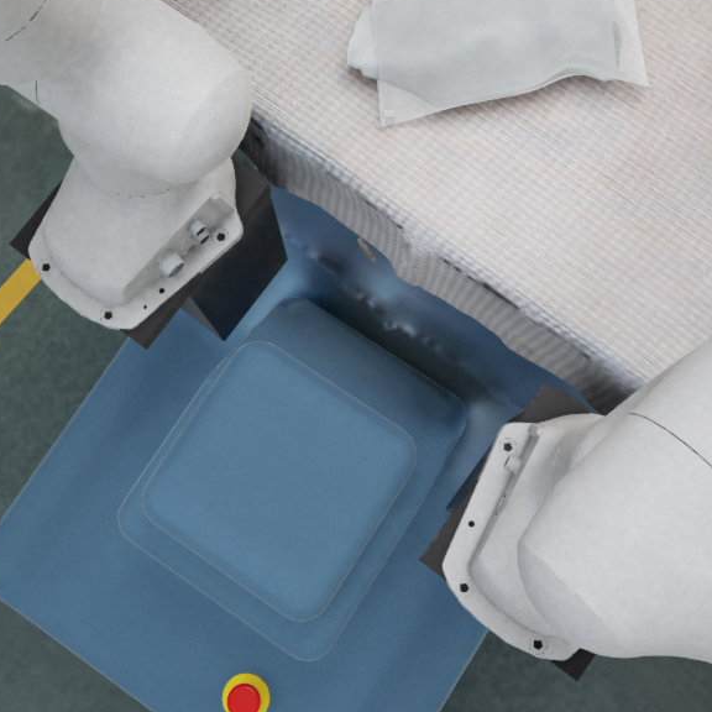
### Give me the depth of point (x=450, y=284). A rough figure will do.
~47 inches

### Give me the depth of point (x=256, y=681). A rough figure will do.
~56 inches

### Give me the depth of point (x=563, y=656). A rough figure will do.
~40 inches

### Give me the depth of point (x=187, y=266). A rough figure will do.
~42 inches

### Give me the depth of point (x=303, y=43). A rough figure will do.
~44 inches

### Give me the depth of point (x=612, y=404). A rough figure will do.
~46 inches

